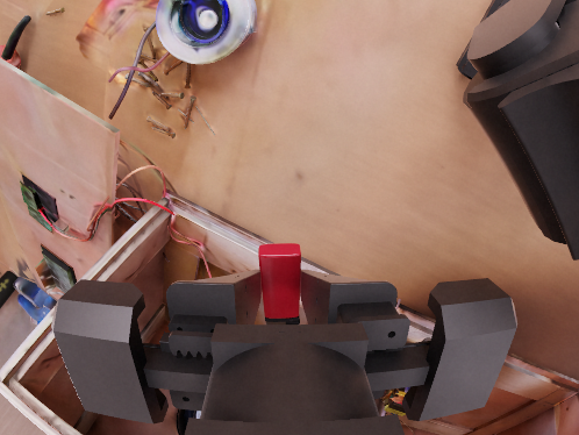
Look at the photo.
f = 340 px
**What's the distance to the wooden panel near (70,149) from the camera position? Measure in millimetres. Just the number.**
263

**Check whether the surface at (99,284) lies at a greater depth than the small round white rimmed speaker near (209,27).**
Nope.

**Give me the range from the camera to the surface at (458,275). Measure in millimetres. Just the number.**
297

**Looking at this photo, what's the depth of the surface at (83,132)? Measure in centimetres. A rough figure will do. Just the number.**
24

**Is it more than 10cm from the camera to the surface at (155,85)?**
Yep.

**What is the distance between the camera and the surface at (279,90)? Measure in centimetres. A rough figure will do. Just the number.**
25

